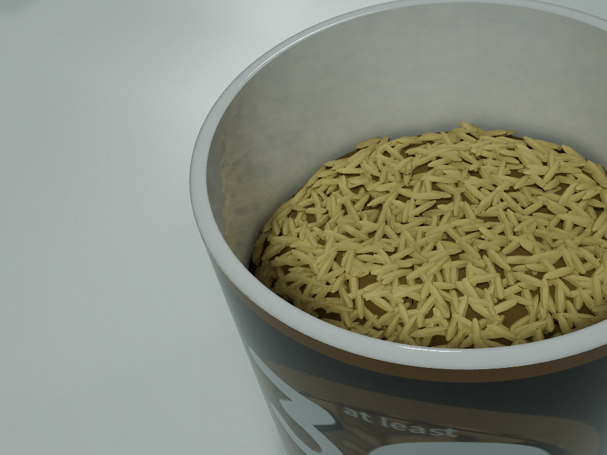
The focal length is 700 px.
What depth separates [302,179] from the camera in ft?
0.55

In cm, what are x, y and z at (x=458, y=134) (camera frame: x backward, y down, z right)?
(-16.6, -2.2, 3.7)

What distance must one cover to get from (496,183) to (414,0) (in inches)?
1.71

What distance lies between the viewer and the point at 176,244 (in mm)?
232

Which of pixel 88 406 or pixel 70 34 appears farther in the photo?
pixel 70 34

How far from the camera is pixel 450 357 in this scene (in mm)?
92

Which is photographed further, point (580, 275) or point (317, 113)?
point (317, 113)

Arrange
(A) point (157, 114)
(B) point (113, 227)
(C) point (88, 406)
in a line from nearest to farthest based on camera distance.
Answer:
1. (C) point (88, 406)
2. (B) point (113, 227)
3. (A) point (157, 114)

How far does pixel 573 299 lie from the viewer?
0.13 metres

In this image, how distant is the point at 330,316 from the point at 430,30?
2.57 inches

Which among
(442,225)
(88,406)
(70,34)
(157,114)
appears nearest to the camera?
(442,225)

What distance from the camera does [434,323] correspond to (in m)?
0.13

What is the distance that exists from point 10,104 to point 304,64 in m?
0.20

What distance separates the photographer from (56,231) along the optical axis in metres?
0.24

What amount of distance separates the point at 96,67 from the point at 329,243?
20.2cm

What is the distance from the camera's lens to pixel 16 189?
0.26m

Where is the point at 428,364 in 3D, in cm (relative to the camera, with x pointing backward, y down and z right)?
(-9.2, 1.8, 1.6)

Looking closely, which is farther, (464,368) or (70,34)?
(70,34)

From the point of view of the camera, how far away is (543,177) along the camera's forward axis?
0.495 ft

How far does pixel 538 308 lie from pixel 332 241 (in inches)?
1.71

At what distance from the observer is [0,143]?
0.28 meters

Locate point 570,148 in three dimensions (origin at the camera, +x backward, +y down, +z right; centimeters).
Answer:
(-15.3, -1.7, 5.9)

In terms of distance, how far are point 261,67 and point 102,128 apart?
0.513 ft
